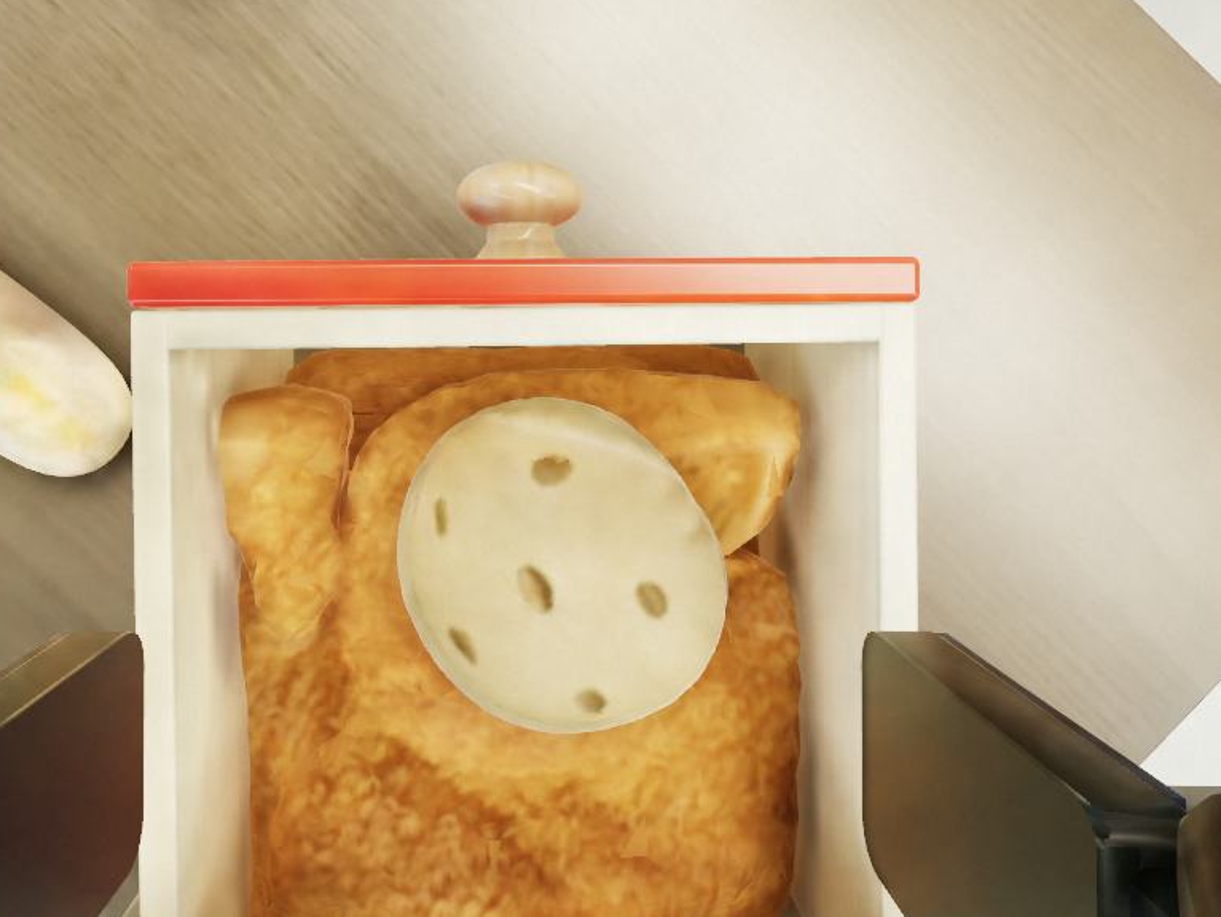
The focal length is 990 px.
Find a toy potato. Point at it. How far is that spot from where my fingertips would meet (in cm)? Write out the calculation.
Where the fingertips would meet: at (501, 707), depth ≈ 10.0 cm
Toy potato: at (557, 544), depth ≈ 14.5 cm
Forward = object depth - fingertip depth = 14.5 - 10.0 = 4.5 cm
Right of the fingertips ≈ 0.7 cm
Down from the fingertips ≈ -0.7 cm
Straight-line distance = sqrt(forward^2 + right^2 + down^2) = sqrt(4.5^2 + 0.7^2 + (-0.7)^2) = 4.6 cm
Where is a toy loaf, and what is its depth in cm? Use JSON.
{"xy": [39, 401], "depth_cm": 21.8}
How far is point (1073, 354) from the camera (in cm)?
24.2
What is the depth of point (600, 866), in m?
0.17
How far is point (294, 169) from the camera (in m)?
0.24
